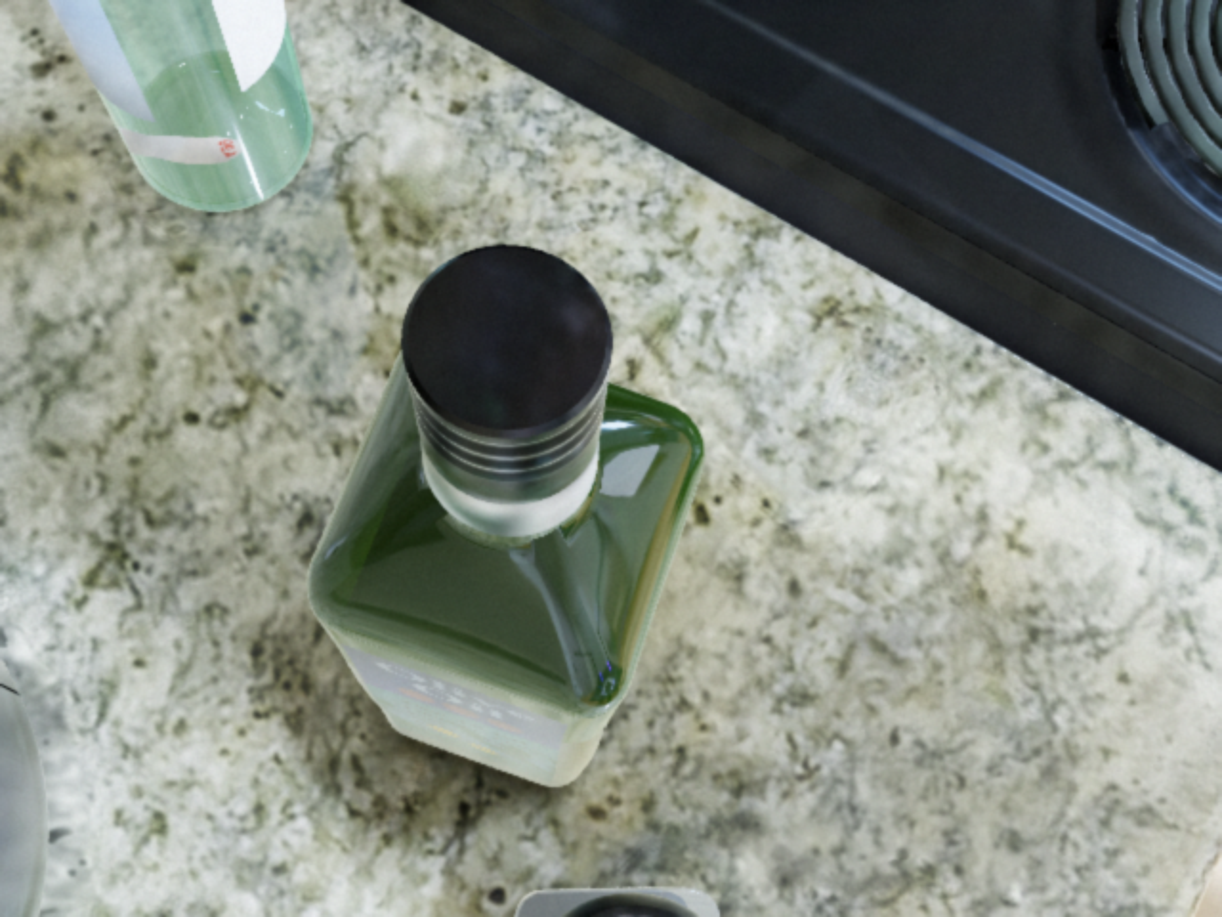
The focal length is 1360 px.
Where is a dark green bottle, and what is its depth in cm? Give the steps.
Position in the image: (533, 593)
Edge pixels: (338, 499), (654, 611)
Size in pixels = sqrt((654 - 338)^2 + (611 - 499)^2) = 335 px
True size: about 6.8 cm
Distance from the camera = focal length * true size / size in pixels = 1360 * 6.8 / 335 = 27.6 cm
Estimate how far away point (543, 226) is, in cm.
54.7
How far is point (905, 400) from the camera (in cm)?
53.3
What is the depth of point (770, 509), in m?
0.516
